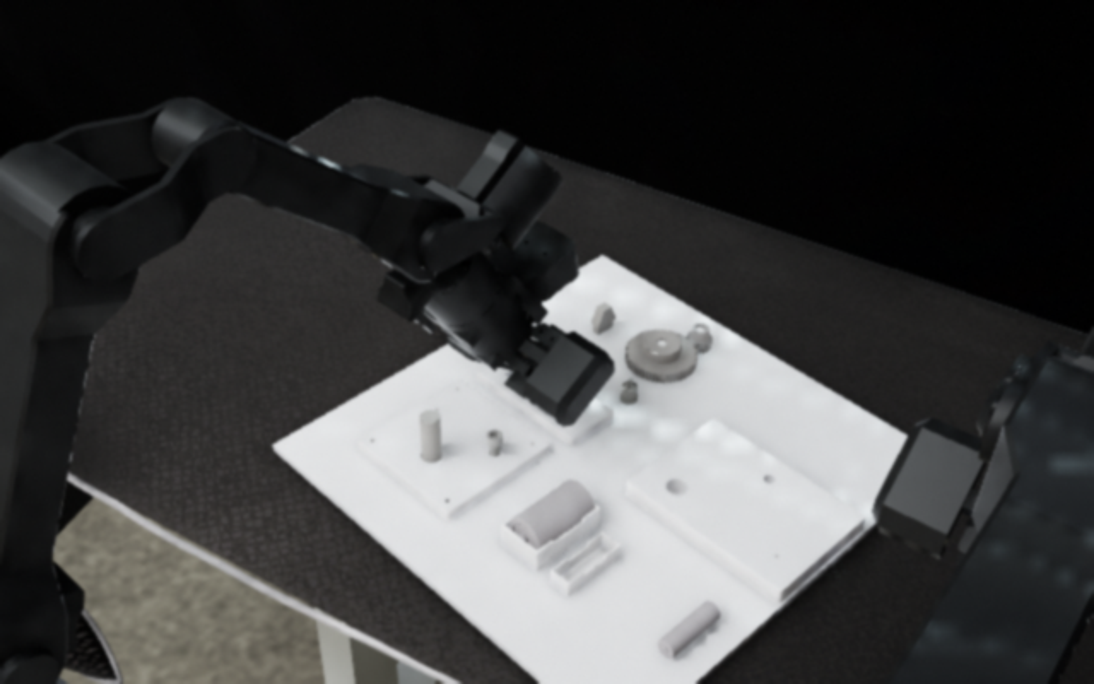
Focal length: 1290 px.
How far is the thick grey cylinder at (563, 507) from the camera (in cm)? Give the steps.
True size ≈ 6.1 cm
Endpoints: (521, 537), (587, 491)
Apparent size = √((587 - 521)² + (537 - 491)²) = 80 px
Distance = focal length × true size / apparent size = 1290 × 6.1 / 80 = 98.4 cm
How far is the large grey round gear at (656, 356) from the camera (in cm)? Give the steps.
True size ≈ 6.2 cm
Endpoints: (625, 356), (696, 356)
Apparent size = 696 - 625 = 71 px
Distance = focal length × true size / apparent size = 1290 × 6.2 / 71 = 112.6 cm
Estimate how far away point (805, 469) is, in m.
1.027
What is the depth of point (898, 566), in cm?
95.9
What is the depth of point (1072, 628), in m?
0.373
